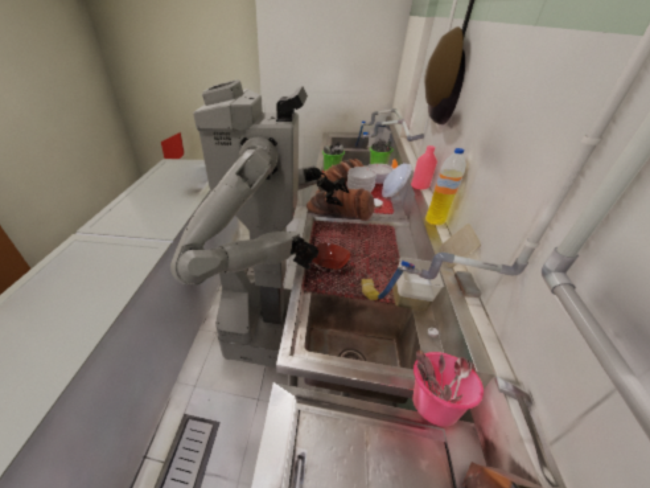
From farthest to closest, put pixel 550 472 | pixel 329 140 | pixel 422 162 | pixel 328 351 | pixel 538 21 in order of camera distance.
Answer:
1. pixel 329 140
2. pixel 422 162
3. pixel 328 351
4. pixel 538 21
5. pixel 550 472

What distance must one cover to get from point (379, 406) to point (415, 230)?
0.929 m

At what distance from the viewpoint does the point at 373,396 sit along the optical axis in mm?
1247

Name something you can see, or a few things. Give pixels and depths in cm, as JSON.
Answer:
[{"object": "pink bottle", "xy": [426, 165], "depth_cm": 169.3}, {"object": "steel hatch lid", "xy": [336, 480], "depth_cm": 79.7}, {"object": "yellow soap bottle", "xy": [441, 195], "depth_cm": 140.2}, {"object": "box", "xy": [506, 487], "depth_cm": 70.8}]

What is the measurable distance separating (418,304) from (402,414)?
1.445 ft

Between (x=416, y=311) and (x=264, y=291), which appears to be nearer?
(x=416, y=311)

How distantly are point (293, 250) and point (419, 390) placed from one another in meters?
0.593

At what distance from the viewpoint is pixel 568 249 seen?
76.2 centimetres

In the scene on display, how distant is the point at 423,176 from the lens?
1.729m

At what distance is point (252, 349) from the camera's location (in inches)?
68.35

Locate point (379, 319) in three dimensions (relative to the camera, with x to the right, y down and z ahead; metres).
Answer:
(0.210, 0.331, 1.425)

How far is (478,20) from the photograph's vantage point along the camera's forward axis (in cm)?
137.2

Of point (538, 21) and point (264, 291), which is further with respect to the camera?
point (264, 291)

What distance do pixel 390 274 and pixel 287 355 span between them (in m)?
0.632

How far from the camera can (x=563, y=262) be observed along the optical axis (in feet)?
2.548

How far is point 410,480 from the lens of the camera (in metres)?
0.831

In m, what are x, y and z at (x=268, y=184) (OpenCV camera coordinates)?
(-0.258, -0.258, 1.243)

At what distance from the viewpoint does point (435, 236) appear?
4.737 ft
